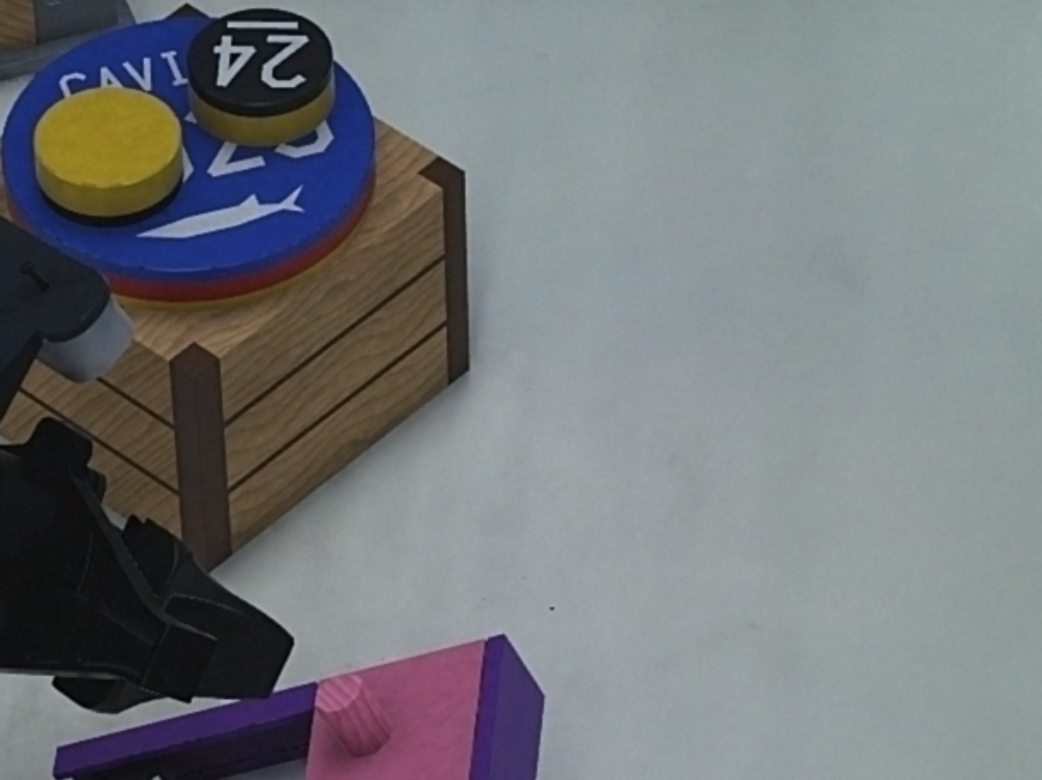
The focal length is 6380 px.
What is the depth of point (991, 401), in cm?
223.7
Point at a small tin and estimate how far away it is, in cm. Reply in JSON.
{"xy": [118, 180], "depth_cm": 213.7}
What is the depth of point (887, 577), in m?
2.182
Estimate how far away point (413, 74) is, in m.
2.370
